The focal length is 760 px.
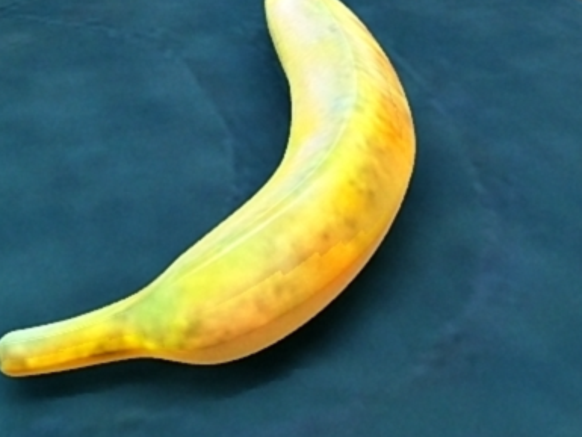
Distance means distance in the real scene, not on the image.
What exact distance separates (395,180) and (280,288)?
0.047 m

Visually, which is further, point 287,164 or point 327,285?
point 287,164

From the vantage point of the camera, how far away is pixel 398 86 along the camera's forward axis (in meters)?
0.239

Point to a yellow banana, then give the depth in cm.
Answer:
(342, 139), 19.8 cm

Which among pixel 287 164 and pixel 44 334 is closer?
pixel 44 334

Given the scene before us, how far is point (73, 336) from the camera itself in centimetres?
18.3

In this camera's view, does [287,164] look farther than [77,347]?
Yes

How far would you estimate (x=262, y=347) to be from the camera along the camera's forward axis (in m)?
0.190

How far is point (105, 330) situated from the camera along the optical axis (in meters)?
0.182

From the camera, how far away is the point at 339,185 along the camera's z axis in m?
0.190

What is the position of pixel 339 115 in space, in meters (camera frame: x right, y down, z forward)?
(0.013, -0.028, 0.208)

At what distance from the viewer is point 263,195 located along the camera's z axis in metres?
0.192

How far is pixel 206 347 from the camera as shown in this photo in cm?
17.6

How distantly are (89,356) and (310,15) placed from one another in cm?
14.0

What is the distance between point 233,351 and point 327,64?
96 mm

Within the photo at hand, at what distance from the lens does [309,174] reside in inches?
7.46

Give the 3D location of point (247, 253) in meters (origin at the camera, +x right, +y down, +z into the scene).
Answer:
(-0.010, 0.008, 0.177)
